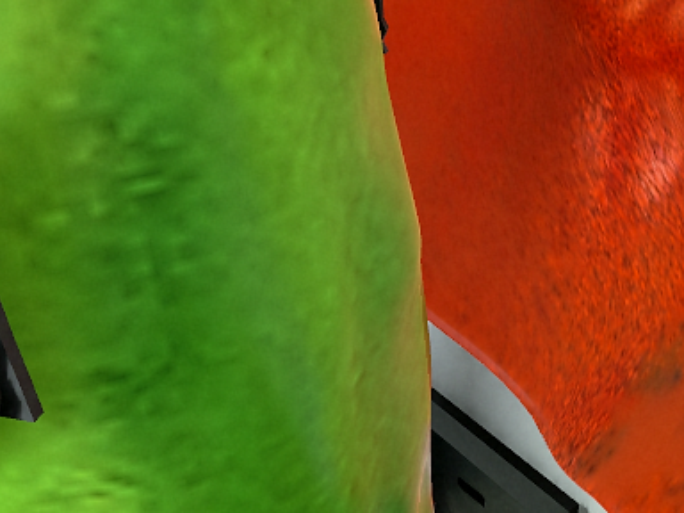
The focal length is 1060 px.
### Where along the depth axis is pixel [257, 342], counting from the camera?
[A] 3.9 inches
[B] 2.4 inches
B

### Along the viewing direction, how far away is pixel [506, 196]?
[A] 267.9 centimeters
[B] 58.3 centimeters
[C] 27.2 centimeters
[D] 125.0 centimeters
C

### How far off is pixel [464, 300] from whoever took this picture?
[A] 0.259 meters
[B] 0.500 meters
A

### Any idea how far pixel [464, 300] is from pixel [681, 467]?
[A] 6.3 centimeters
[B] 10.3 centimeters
A

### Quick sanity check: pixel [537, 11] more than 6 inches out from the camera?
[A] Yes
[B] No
A

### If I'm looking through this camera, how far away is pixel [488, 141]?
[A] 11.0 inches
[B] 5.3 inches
A

